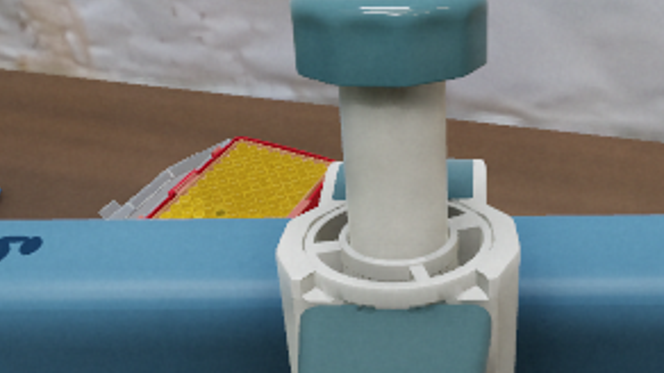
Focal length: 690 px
how far the surface at (148, 37) from the surface at (551, 89)
Use a full sentence.
The distance from the surface at (148, 37) to the surface at (551, 89) is 0.382 m.
Say whether the surface at (335, 199) sits closer to the lens than the surface at (148, 37) does. Reply YES or NO.
YES.
Which is at less depth: the surface at (55, 269) or the surface at (164, 37)? Use a full sentence.
Of the two, the surface at (55, 269) and the surface at (164, 37), the one nearest the camera is the surface at (55, 269).
Could you figure out which of the surface at (551, 89) and the surface at (401, 315) is farther away? Use a full sentence.
In terms of distance to the camera, between the surface at (551, 89) and the surface at (401, 315) the larger belongs to the surface at (551, 89).
How far does the surface at (308, 326) lie from the point of view of this shot? Use a full sentence.
The surface at (308, 326) appears at a camera distance of 0.066 m.
Between the surface at (308, 326) and the surface at (335, 199), what's the distance? Use a full sentence.
The surface at (308, 326) and the surface at (335, 199) are 0.021 m apart.
How far off is the surface at (401, 315) from the surface at (164, 37)? Use a full sentence.
Measured in 3D, the distance from the surface at (164, 37) to the surface at (401, 315) is 0.647 m.
